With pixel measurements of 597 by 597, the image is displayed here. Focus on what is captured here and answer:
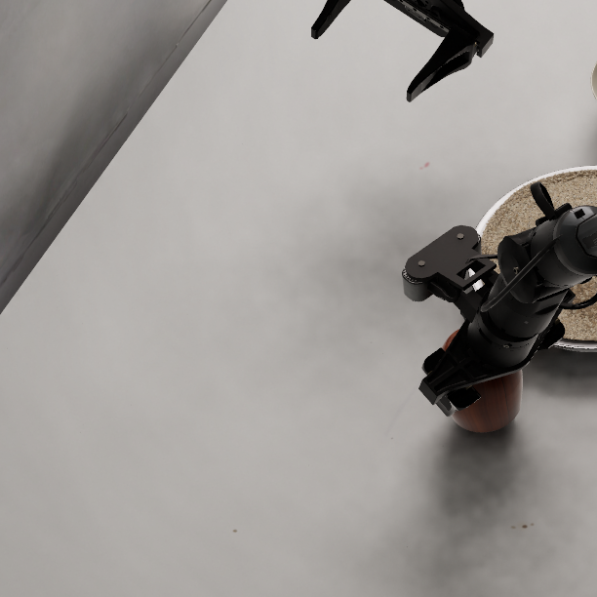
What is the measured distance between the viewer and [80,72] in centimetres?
356.5

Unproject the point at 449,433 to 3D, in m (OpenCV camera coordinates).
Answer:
(0.134, 0.120, 3.319)

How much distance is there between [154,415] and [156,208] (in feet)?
0.866

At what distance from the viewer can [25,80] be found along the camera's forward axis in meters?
3.480

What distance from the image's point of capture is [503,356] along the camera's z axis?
10.428ft

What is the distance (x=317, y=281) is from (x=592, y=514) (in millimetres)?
387

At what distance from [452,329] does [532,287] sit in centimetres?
35.7

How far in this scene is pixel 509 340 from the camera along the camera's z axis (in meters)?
3.153

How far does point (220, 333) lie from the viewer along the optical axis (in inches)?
135.06

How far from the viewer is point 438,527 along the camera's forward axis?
10.647ft

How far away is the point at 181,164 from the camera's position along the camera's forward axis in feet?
11.774

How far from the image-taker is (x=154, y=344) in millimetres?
3429

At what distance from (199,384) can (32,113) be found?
319mm

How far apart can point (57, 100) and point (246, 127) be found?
19.6 centimetres

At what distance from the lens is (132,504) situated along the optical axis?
3.298 metres

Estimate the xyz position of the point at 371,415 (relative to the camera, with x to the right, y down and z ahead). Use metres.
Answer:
(0.065, 0.105, 3.343)

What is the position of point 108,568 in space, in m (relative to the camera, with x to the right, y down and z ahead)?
(-0.165, 0.235, 3.251)
